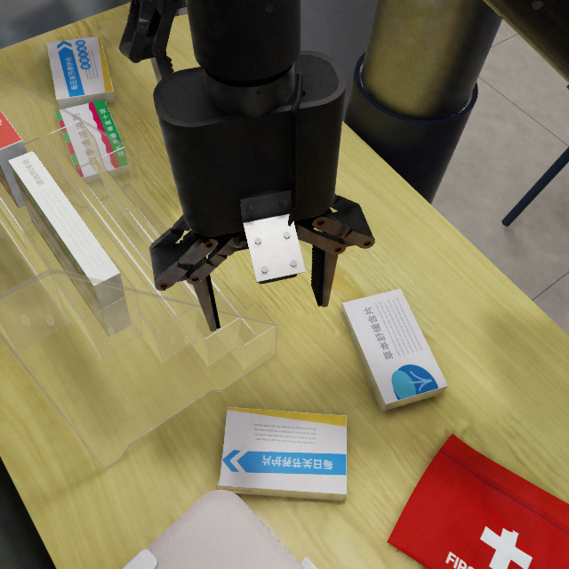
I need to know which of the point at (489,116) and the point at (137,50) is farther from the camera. point at (489,116)
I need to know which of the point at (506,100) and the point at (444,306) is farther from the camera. point at (506,100)
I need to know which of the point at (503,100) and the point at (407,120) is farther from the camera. point at (503,100)
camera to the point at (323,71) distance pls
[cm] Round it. 30
